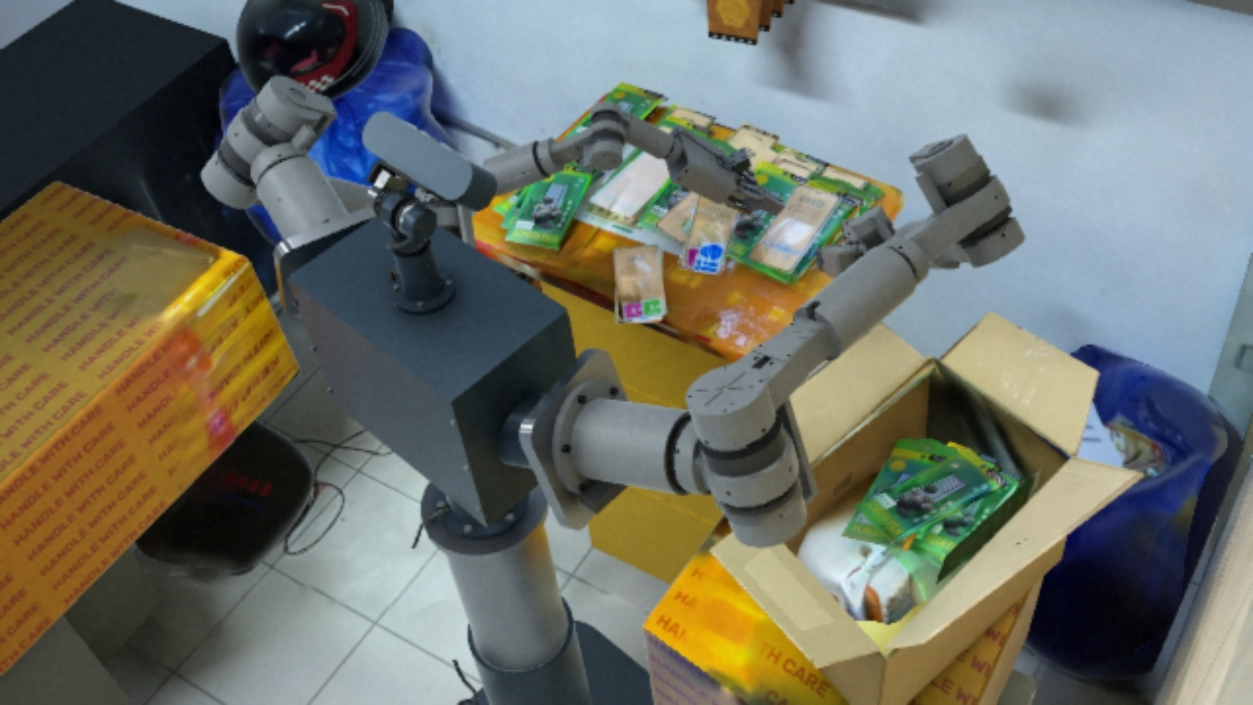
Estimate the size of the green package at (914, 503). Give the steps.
Physical size ≈ 18.8 cm
Opposite edges: (872, 524), (989, 466)
Apparent size = √((989 - 872)² + (524 - 466)²) = 131 px
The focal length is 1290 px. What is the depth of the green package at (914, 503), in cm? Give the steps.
Depth = focal length · physical size / apparent size = 1290 · 18.8 / 131 = 185.1 cm
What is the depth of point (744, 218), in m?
2.090
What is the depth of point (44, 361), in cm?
228.4
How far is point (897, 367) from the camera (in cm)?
181.1
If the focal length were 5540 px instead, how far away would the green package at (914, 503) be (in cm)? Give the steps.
Depth = focal length · physical size / apparent size = 5540 · 18.8 / 131 = 795.1 cm
